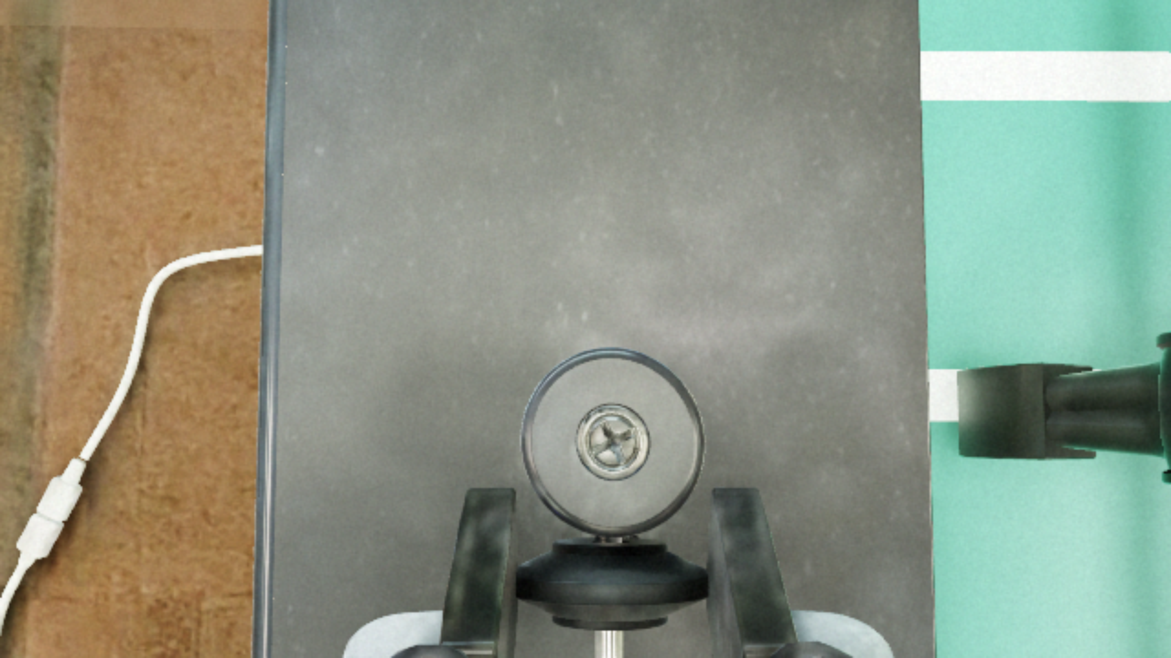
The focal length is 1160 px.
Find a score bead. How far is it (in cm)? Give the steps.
Location: (643, 567)
Endpoints: (612, 543), (612, 630)
Size in the image = 630 − 543 = 87 px
True size ≈ 1.3 cm
Distance from the camera = focal length × true size ÷ size in the image = 1160 × 1.3 ÷ 87 = 17.3 cm
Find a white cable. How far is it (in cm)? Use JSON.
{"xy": [59, 496], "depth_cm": 101.9}
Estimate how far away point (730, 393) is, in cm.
20.0
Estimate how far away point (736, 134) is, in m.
0.205
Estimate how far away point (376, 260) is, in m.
0.202
